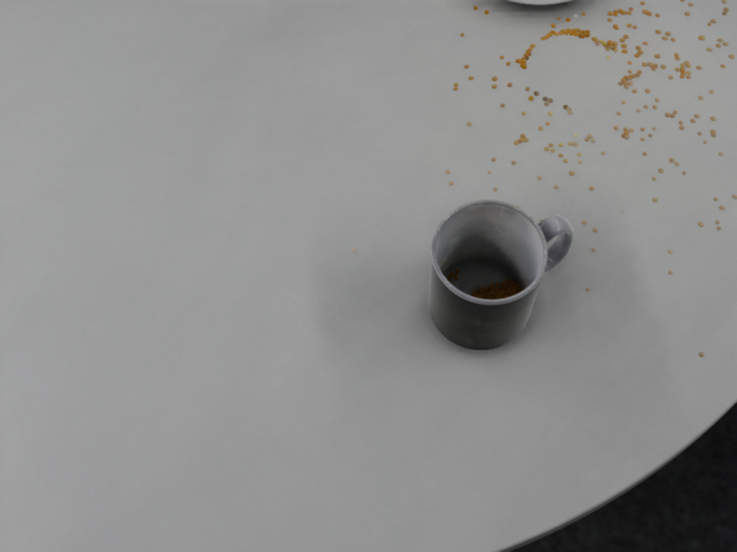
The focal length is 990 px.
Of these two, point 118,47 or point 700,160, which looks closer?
point 700,160

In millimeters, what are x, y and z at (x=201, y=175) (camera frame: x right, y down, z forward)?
(-152, -92, 902)

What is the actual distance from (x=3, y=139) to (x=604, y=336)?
0.575 meters

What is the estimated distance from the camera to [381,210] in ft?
2.894

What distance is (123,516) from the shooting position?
2.523ft

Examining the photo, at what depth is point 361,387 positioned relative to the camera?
2.659 ft

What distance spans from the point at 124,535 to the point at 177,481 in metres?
0.056

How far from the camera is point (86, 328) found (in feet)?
2.753

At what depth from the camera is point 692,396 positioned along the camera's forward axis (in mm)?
801

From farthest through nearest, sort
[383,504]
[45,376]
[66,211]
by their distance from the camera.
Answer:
1. [66,211]
2. [45,376]
3. [383,504]

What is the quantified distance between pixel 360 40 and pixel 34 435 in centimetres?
47.5

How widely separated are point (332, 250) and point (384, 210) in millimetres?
60

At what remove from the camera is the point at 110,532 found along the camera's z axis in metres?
0.764

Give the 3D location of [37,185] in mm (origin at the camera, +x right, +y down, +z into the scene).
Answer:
(-302, -83, 902)

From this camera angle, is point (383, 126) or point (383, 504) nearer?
point (383, 504)

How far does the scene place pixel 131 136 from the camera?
36.31 inches

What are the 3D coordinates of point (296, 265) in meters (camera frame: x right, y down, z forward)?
(-0.063, -0.009, 0.860)

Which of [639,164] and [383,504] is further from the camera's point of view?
[639,164]

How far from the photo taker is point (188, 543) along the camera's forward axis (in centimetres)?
75.9

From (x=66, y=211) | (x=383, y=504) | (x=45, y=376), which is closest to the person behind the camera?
(x=383, y=504)

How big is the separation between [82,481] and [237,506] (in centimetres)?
12.6

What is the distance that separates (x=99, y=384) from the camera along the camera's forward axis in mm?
817

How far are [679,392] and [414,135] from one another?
1.075ft
